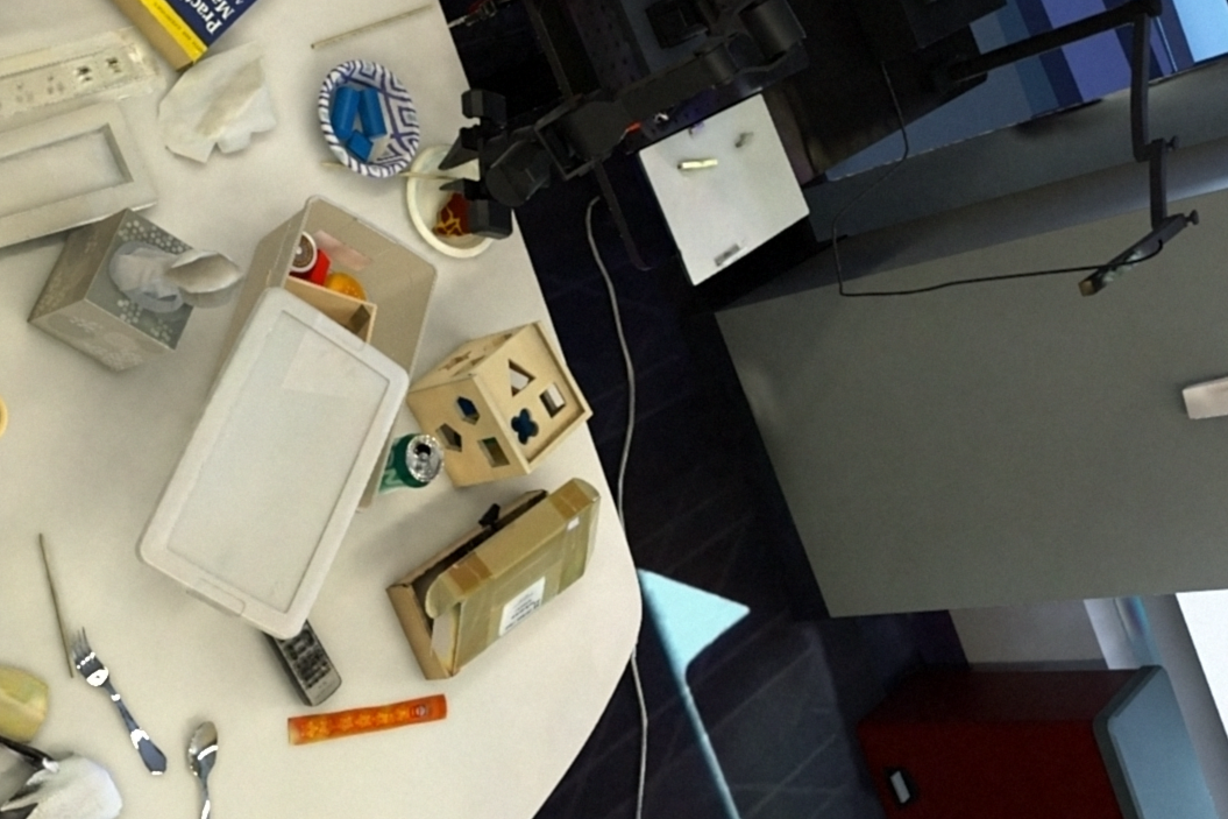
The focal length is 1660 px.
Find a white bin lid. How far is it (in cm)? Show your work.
Position in the image: (310, 431)
Endpoints: (208, 605), (343, 327)
Size in pixels = √((343 − 208)² + (605 − 327)²) = 309 px
Real size ≈ 33.7 cm
Depth = focal length × real size / size in pixels = 1660 × 33.7 / 309 = 181.0 cm
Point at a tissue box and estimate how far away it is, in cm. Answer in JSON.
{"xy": [86, 281], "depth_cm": 166.7}
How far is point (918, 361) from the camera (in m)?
3.19
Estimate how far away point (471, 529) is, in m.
2.09
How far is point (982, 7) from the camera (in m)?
2.79
